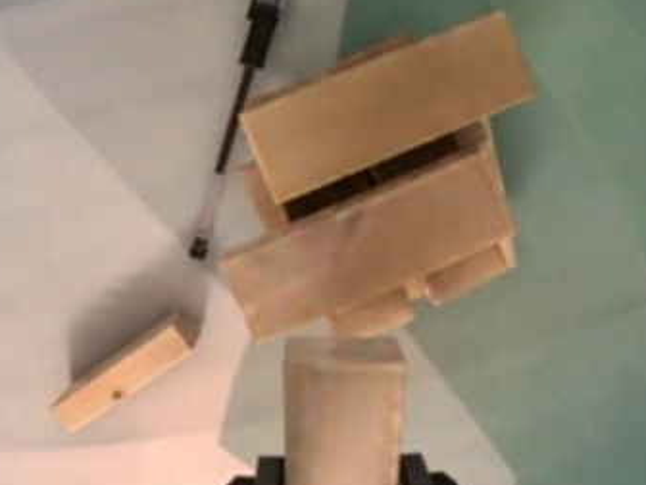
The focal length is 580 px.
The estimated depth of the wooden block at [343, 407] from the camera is 11.7cm.
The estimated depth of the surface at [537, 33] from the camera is 24.0cm.
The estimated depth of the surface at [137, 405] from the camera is 26.4cm.
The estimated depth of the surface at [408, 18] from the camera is 23.7cm.
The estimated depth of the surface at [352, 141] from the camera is 14.3cm.
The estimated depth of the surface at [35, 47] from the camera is 23.3cm.
